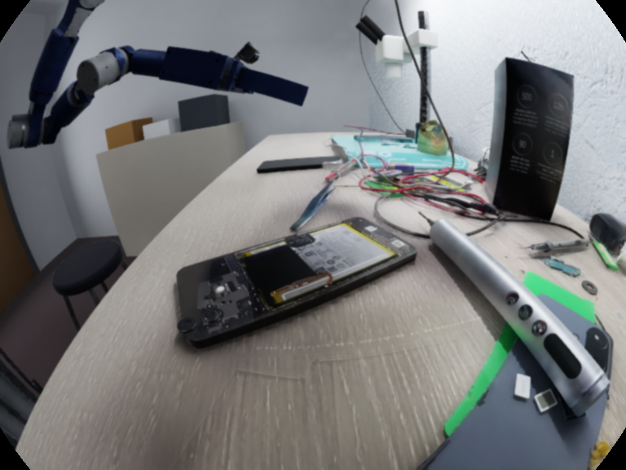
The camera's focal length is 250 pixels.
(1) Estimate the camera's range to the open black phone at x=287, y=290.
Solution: The depth at the open black phone at x=287, y=290 is 14.1 cm.
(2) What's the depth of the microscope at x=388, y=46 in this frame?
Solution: Looking through the camera, the microscope at x=388, y=46 is about 53.1 cm away.
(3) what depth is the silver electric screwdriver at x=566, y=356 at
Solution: The distance between the lens and the silver electric screwdriver at x=566, y=356 is 5.9 cm.
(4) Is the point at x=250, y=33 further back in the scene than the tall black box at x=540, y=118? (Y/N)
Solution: Y
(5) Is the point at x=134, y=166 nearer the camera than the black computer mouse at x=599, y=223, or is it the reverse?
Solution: Of the black computer mouse at x=599, y=223 and the point at x=134, y=166, the one nearer the lens is the black computer mouse at x=599, y=223.
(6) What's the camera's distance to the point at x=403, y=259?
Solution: Along the camera's viewing axis, the point at x=403, y=259 is 16.5 cm out.
